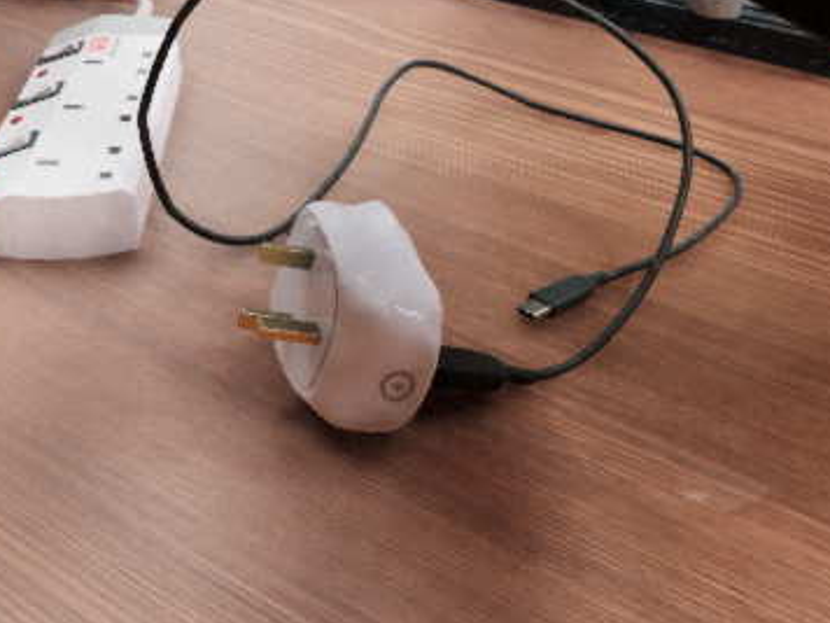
sensor-to-black usb plug near <460, 365> distance ... 13.6 in.
distance camera to the white charger adapter ... 12.4 in.
the black usb-c plug near <560, 302> range from camera ... 15.6 in.
